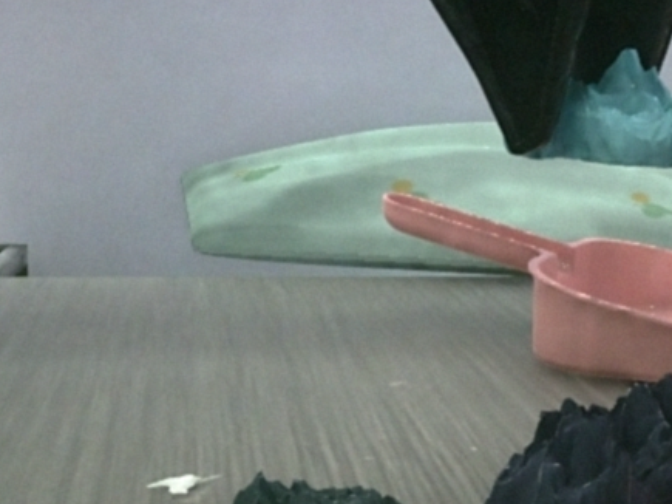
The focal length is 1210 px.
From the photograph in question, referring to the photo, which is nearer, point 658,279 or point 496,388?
point 496,388

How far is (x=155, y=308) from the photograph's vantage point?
0.534 m

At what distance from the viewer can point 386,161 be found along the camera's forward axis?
65.1cm

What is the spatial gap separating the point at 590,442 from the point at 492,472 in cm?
8.1

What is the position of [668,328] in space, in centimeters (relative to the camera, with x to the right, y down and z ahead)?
(11.1, 2.5, 39.6)

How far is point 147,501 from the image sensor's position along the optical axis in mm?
294

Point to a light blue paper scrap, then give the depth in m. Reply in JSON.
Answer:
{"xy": [623, 96], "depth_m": 0.347}

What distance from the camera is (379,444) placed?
33.9 centimetres

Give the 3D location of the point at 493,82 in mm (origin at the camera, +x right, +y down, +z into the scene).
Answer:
(46, -49, 350)

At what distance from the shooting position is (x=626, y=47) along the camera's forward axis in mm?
367

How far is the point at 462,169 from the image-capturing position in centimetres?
64.3

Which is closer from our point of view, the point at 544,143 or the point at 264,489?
the point at 264,489

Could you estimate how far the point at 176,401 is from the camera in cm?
38.4

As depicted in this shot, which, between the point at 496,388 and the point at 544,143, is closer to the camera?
the point at 544,143

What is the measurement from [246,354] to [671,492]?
0.225 metres

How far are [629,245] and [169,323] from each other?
201mm

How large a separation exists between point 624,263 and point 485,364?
12.1 cm

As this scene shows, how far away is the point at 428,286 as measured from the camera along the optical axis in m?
0.597
